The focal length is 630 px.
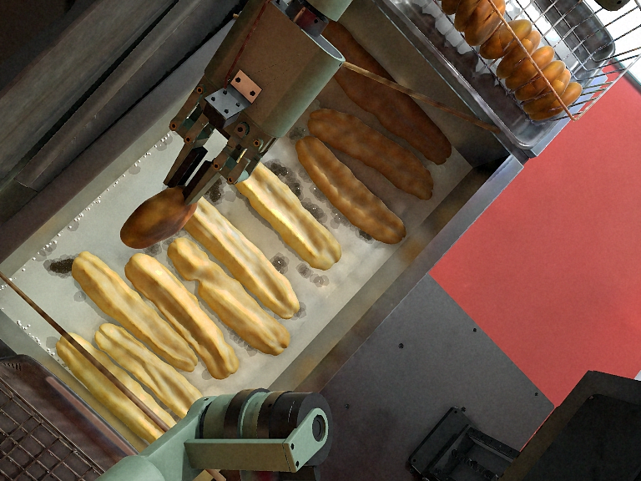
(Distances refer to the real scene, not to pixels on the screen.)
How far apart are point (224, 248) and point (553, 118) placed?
603 millimetres

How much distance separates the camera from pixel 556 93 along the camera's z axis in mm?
949

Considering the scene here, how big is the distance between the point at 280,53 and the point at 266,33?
21 millimetres

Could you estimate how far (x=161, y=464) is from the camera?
56.7 centimetres

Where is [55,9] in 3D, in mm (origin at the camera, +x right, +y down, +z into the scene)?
(-425, -370, 1013)

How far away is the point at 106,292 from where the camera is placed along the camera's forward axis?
1.056 meters

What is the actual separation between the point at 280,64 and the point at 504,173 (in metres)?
0.656

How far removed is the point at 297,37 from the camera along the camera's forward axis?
21.29 inches

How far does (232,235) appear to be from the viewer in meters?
1.120

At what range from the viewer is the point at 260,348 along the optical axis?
1.125 m

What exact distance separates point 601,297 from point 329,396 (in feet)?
3.500

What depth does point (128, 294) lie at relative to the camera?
1.073 metres

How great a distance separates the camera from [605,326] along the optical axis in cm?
201.3

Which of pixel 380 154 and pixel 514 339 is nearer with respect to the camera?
pixel 380 154

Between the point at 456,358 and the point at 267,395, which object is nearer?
the point at 267,395

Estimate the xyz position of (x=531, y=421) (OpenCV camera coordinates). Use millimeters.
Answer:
(515, 442, 1543)

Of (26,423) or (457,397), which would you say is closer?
(26,423)
